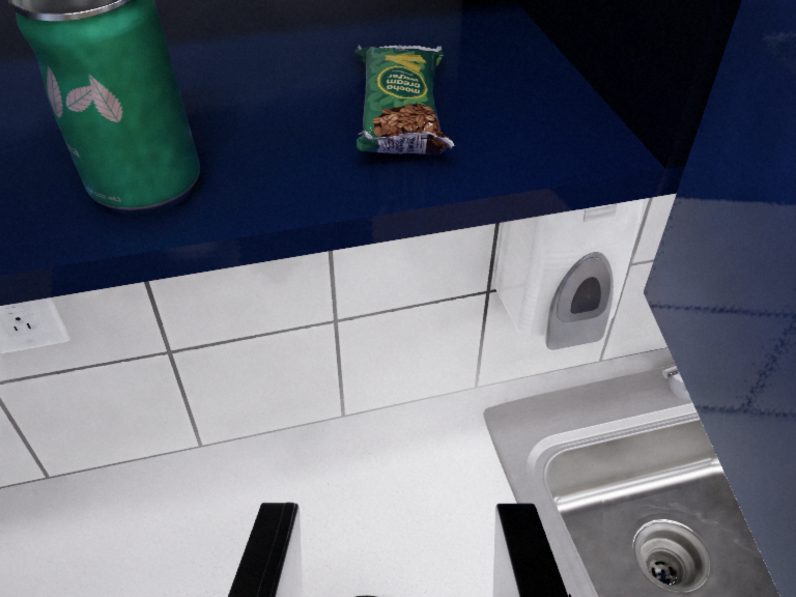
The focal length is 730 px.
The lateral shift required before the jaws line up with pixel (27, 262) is 16.9 cm to the left.
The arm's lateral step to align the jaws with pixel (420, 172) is 1.2 cm to the right.
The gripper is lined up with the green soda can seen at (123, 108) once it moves 11.7 cm to the left and 8.5 cm up.
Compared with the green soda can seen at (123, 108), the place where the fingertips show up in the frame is lower.
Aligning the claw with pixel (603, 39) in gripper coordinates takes 12.0 cm to the right and 12.7 cm up.
